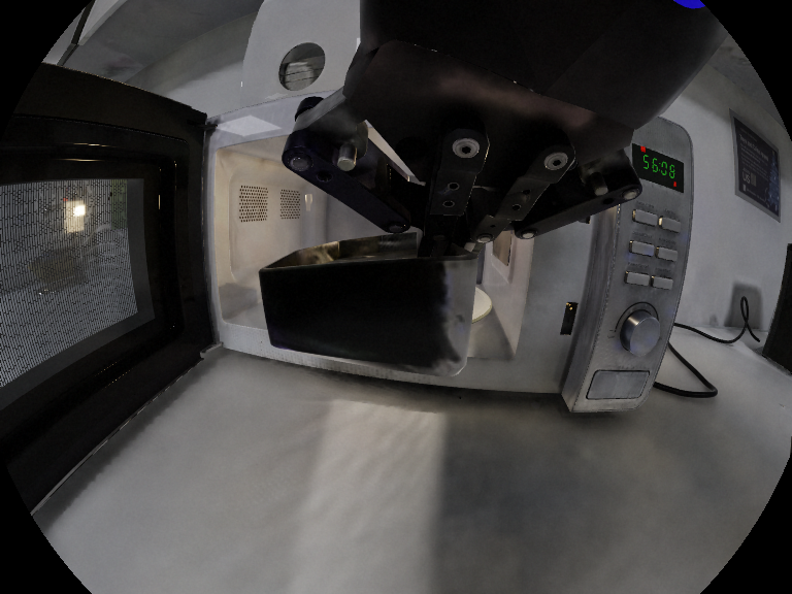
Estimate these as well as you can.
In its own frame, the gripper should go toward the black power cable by 28.2 cm to the right and 10.6 cm down.
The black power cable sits 21.4 cm from the camera.
